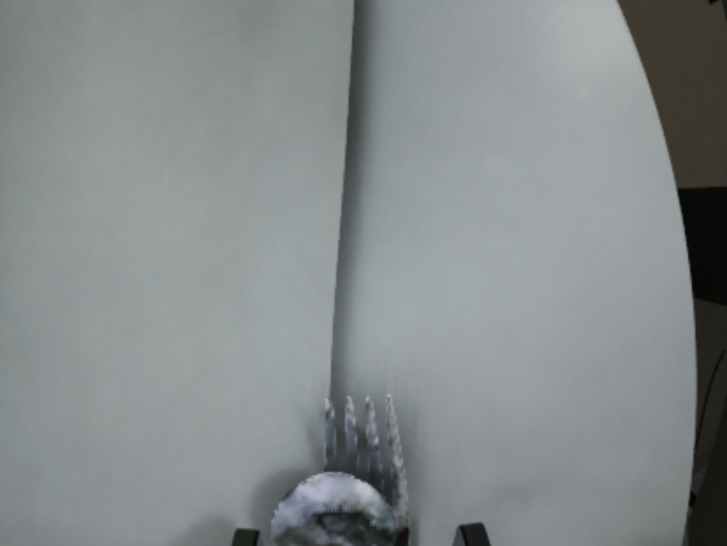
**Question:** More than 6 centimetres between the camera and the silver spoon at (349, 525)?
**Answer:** yes

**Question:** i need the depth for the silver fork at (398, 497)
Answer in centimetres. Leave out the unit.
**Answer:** 12.3

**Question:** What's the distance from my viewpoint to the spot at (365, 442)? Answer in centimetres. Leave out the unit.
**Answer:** 12.4

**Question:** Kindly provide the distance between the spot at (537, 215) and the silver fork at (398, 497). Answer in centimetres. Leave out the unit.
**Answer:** 9.3

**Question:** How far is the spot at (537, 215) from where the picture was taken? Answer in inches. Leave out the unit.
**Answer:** 4.6

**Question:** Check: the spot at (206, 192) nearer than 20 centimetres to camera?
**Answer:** yes

